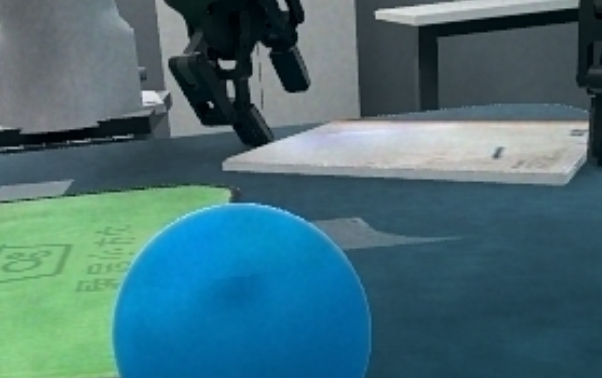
I need to know which of the point at [521, 119] and the white notebook near [406, 160] is farther from the camera. point at [521, 119]
what is distance between the blue ball near [249, 322] and the point at [521, 119]
Answer in cm. 52.2
Find the depth of the point at [275, 314]. Answer in cm. 18.1
What's the as-the-crow-flies distance from the point at [108, 264] to the white notebook near [406, 160], in cm? 21.9
How much is the distance from the point at [7, 206] to the point at [598, 163], in cm? 34.0
Find out if the blue ball near [249, 322] is farther than 9.5 centimetres from the camera
Yes or no? Yes.
Compared with the point at [130, 122], is the point at [108, 264] closer to the camera? Yes or no? Yes.
